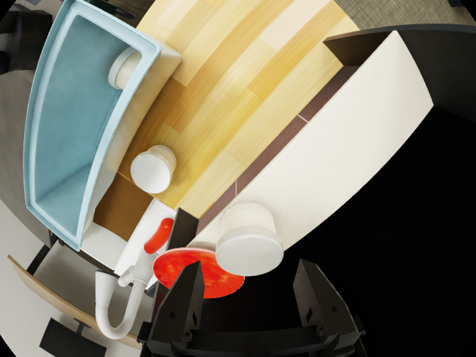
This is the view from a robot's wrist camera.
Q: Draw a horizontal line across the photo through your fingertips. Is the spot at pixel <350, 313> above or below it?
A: below
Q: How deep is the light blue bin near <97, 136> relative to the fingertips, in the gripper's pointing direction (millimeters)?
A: 173 millimetres
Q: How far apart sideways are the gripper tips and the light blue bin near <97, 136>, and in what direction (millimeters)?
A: left by 223 millimetres
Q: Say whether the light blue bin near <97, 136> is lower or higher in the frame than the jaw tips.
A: higher
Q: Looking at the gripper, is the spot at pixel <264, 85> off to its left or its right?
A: right
